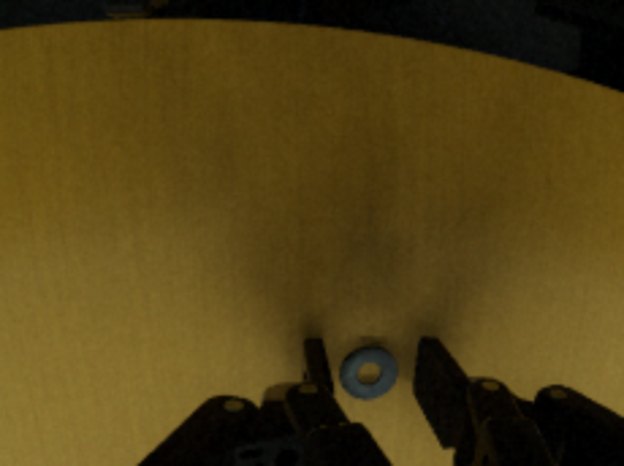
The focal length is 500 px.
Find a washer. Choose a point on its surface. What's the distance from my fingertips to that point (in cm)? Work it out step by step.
Where the fingertips would meet: pixel (368, 362), depth: about 16.9 cm
Washer: pixel (386, 364), depth: about 16.6 cm
Ahead = object depth - fingertip depth = 16.6 - 16.9 = -0.3 cm
Right of the fingertips: about 0.6 cm
Down from the fingertips: about 0.0 cm
Straight-line distance = sqrt(ahead^2 + right^2 + down^2) = sqrt((-0.3)^2 + 0.6^2 + 0.0^2) = 0.7 cm
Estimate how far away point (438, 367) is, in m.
0.144
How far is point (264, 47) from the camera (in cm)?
13.6
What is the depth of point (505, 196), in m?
0.150
